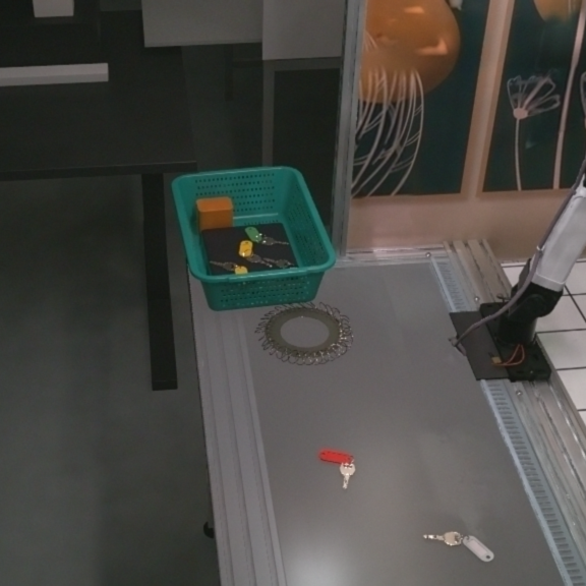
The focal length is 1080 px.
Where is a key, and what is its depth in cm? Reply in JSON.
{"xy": [448, 536], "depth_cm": 152.7}
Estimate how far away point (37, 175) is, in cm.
244.8
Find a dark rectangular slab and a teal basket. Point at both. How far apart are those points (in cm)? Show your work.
Dark rectangular slab: pixel (224, 247), depth ≈ 205.7 cm
Teal basket: pixel (286, 202), depth ≈ 217.4 cm
Gap across the image ≈ 15.7 cm
Depth gap = 217.4 - 205.7 = 11.7 cm
Total distance = √(gap across the image² + depth gap²) = √(15.7² + 11.7²) = 19.6 cm
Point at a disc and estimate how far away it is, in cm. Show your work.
Position in the image: (327, 346)
Opposite edges: (264, 333), (352, 333)
Apparent size = 352 - 264 = 88 px
Physical size ≈ 15.4 cm
Distance from the camera = focal length · physical size / apparent size = 1080 · 15.4 / 88 = 189.0 cm
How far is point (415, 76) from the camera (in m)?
1.903
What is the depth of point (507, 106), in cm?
195.7
